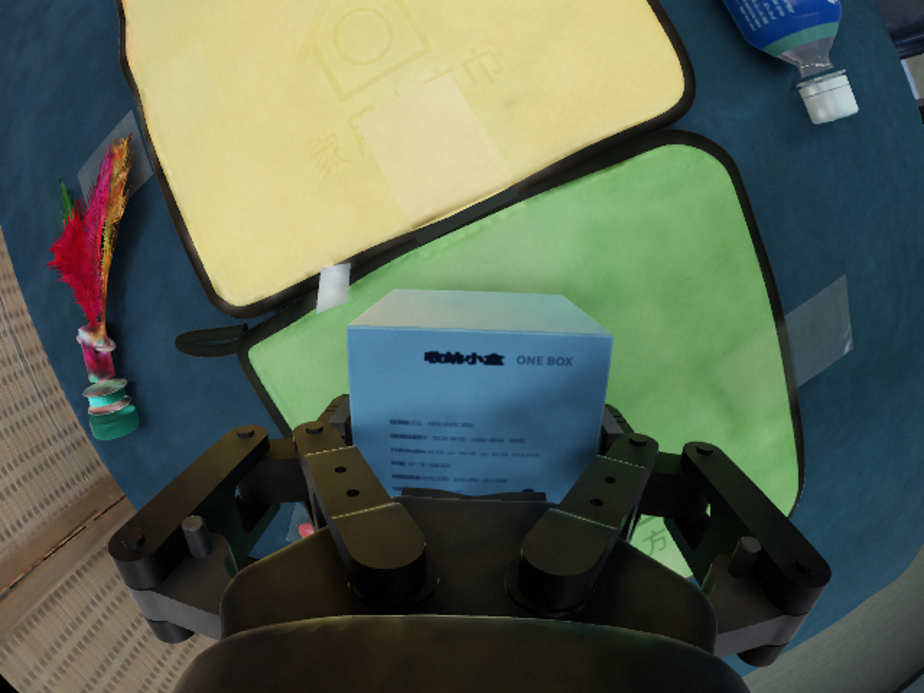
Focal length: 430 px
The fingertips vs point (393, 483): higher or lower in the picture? Higher
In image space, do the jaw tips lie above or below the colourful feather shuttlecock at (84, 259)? Below
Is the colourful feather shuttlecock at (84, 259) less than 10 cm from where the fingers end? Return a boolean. False
